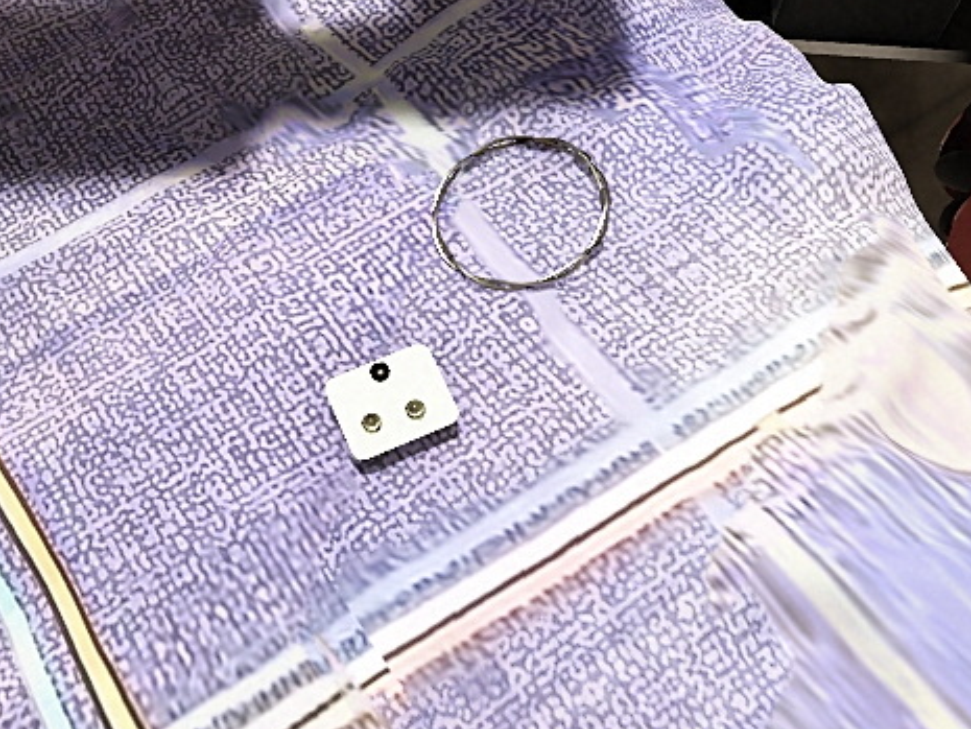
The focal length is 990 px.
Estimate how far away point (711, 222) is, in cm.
28.5
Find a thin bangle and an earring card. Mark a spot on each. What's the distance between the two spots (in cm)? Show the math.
Thin bangle: pixel (594, 243), depth ~ 28.1 cm
Earring card: pixel (422, 397), depth ~ 26.2 cm
Offset in the image plane ~ 6.6 cm
Depth offset = 28.1 - 26.2 = 1.9 cm
Distance = sqrt(offset in the image plane**2 + depth offset**2) = sqrt(6.6**2 + 1.9**2) = 6.9 cm
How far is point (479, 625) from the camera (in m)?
0.246
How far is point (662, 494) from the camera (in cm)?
25.1
